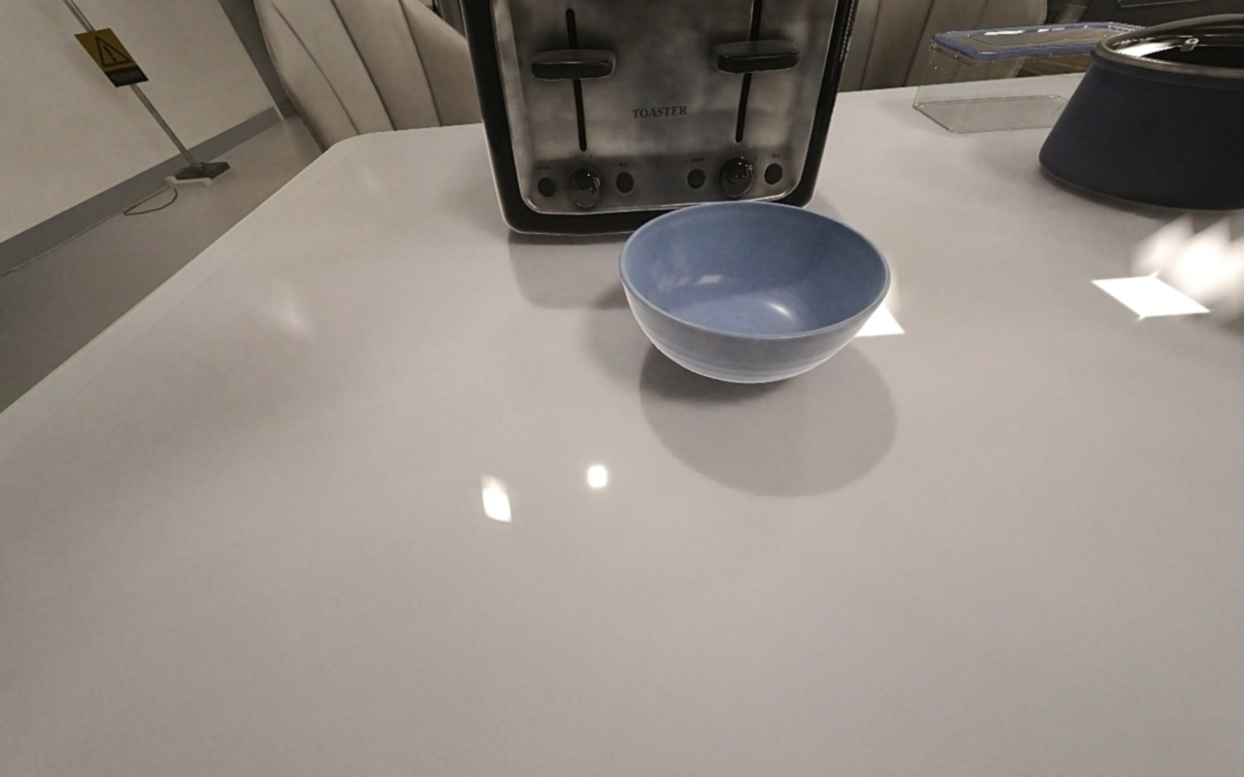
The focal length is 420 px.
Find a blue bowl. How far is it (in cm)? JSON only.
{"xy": [812, 297], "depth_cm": 25.2}
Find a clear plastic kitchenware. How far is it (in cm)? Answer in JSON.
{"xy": [1071, 54], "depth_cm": 40.7}
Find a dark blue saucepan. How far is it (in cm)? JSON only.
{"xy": [1185, 121], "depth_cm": 29.8}
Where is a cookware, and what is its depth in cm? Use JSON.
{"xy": [1205, 43], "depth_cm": 29.1}
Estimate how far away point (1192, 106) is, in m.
0.293
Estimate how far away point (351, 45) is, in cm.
102.3
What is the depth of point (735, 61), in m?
0.249
